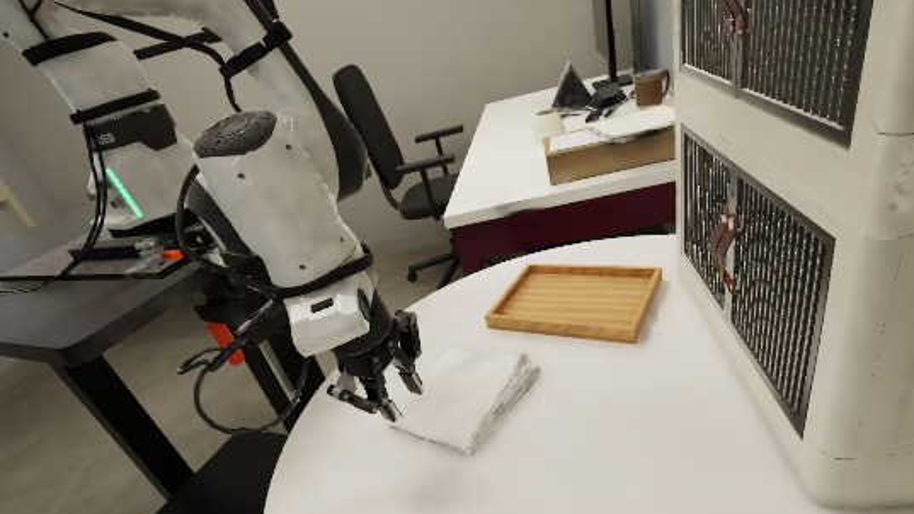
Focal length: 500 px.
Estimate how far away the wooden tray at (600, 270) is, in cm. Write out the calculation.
Physical size ≈ 22.0 cm
Opposite edges: (531, 268), (655, 272)
Size in pixels = √((655 - 531)² + (272 - 268)²) = 124 px
Distance from the camera = focal length · physical size / size in pixels = 500 · 22.0 / 124 = 88.7 cm
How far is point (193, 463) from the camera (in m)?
1.925
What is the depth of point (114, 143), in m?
0.701
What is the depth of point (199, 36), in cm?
106.4
